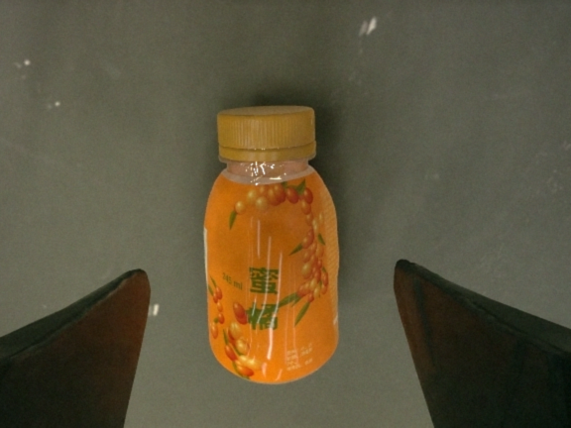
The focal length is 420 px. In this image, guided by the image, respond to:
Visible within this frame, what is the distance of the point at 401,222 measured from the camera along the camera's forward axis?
224mm

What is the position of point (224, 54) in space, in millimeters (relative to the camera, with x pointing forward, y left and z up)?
(187, 28, 72)

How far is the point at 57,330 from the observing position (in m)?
0.088

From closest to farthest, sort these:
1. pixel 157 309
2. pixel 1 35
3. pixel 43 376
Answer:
1. pixel 43 376
2. pixel 1 35
3. pixel 157 309

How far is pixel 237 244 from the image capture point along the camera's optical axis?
0.165 metres

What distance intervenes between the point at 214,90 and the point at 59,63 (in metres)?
0.072

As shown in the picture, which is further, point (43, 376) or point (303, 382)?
point (303, 382)

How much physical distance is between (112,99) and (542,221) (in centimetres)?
22.5

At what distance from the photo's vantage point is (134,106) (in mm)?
193

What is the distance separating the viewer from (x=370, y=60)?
0.191m

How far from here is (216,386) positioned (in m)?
0.265

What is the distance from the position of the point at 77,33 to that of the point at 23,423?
0.543 ft

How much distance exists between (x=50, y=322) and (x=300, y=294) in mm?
97

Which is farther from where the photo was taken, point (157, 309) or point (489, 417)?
point (157, 309)

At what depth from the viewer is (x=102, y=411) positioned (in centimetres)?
10.6

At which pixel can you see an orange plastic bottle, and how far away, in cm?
(292, 280), 16.4 cm

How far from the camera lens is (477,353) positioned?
0.096 meters

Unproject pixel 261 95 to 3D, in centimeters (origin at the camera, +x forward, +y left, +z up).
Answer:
(19.5, 1.2, 5.5)
